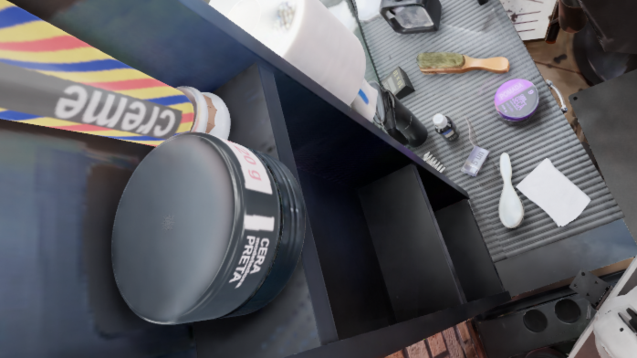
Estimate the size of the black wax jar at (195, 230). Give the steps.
True span: about 8.6 cm
Edges: (164, 324), (226, 139)
Span in pixels = sqrt((226 - 164)^2 + (324 - 139)^2) = 195 px
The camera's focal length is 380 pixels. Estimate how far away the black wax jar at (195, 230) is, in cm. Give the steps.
Distance from the camera = focal length * true span / span in pixels = 380 * 8.6 / 195 = 16.8 cm
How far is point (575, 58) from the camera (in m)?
1.59
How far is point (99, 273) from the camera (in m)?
0.19
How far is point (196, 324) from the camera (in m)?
0.22
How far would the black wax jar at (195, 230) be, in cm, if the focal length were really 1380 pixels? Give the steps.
Distance from the camera = focal length * true span / span in pixels = 1380 * 8.6 / 195 = 60.9 cm
